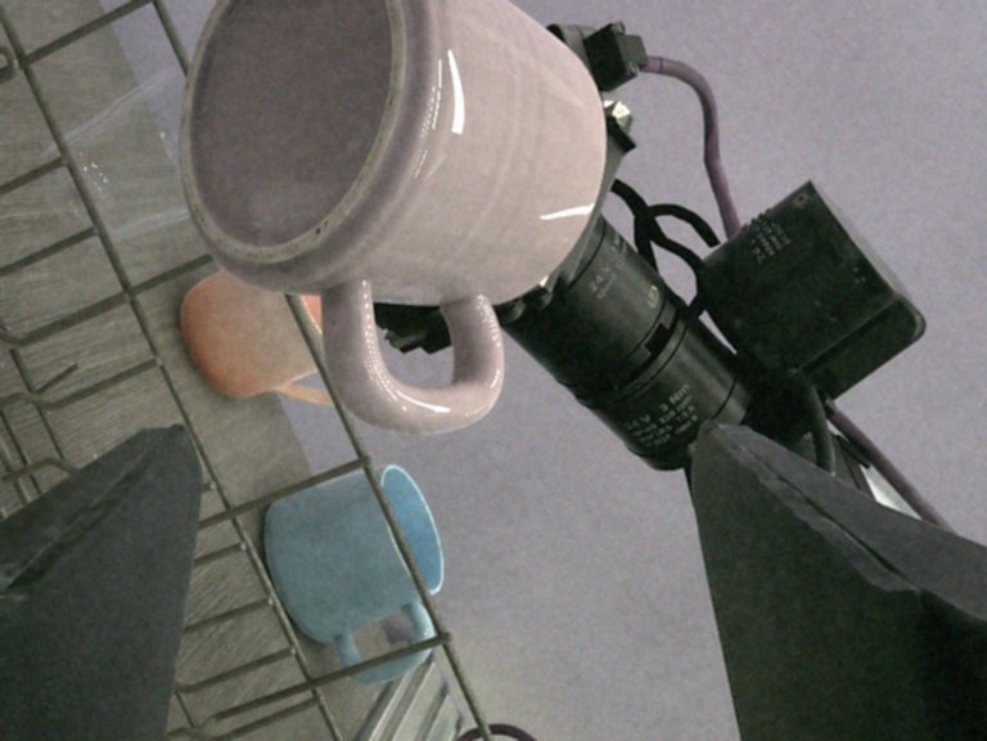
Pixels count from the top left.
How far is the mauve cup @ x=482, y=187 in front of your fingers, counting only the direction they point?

0.141 m.

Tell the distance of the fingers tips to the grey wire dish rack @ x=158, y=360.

0.338 m.

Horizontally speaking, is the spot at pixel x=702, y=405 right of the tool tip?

Yes.

